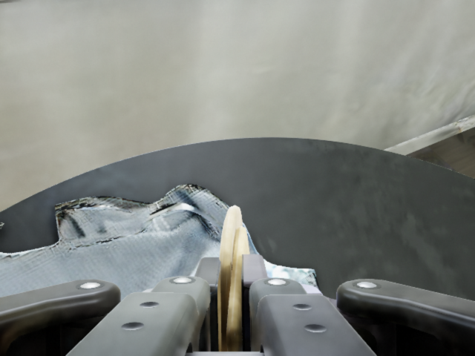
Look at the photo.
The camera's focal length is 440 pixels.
Is pixel (392, 268) rightward of where the gripper currently is? -> yes
Calculate the end-effector-frame translation, excluding approach, that aligns the gripper with pixel (243, 231). (in centimeters) -> 0.4 cm right, 1.6 cm up
Would you say pixel (331, 285) is left or right of the gripper? -> right
Is pixel (331, 285) beyond where the jaws end up after a 26 cm advance along their pointing direction? -> yes
